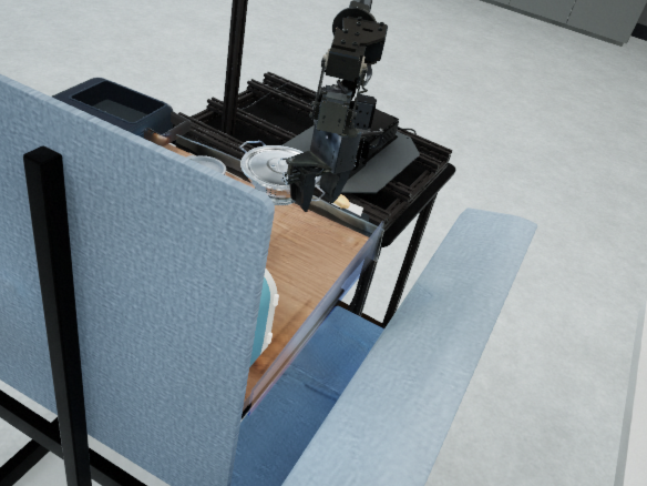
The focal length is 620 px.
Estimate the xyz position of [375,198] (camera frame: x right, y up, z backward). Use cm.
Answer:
(9.6, 8.3, -115.3)

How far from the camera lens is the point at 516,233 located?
81.2cm

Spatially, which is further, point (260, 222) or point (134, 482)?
point (134, 482)

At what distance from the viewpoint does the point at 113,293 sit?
22.23 inches

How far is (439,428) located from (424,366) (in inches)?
3.16

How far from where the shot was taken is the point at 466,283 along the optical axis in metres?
0.732

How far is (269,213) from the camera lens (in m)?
0.432

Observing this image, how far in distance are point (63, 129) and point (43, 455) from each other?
42.76 inches

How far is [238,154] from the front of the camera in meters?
1.113

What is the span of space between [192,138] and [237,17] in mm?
231

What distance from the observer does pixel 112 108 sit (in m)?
1.081

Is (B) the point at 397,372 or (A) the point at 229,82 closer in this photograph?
(B) the point at 397,372

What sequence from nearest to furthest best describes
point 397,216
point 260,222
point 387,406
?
point 260,222
point 387,406
point 397,216

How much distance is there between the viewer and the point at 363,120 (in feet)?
3.377

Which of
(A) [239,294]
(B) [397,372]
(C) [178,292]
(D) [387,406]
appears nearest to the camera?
(A) [239,294]

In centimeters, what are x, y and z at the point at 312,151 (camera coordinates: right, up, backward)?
(-1.2, 10.2, -69.4)

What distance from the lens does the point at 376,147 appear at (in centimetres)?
106.6

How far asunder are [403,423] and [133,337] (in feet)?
0.859

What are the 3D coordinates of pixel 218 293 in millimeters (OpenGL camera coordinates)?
(-84, -40, -498)

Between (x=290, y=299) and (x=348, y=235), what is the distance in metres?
0.172

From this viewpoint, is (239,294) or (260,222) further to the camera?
(239,294)

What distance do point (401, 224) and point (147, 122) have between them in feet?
1.518

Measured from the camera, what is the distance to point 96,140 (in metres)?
0.473
